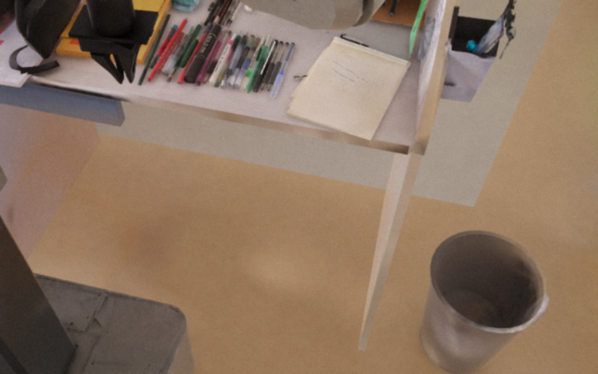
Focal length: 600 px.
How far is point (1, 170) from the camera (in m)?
0.768
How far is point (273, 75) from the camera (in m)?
0.923
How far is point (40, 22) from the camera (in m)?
0.905
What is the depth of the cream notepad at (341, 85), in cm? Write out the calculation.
True span ~ 13.8 cm
Endpoints: (306, 73), (389, 102)
Span in the image = sqrt((389 - 306)**2 + (102 - 73)**2) = 88 px
Depth = focal length * true span / span in the image = 600 * 13.8 / 88 = 94.1 cm
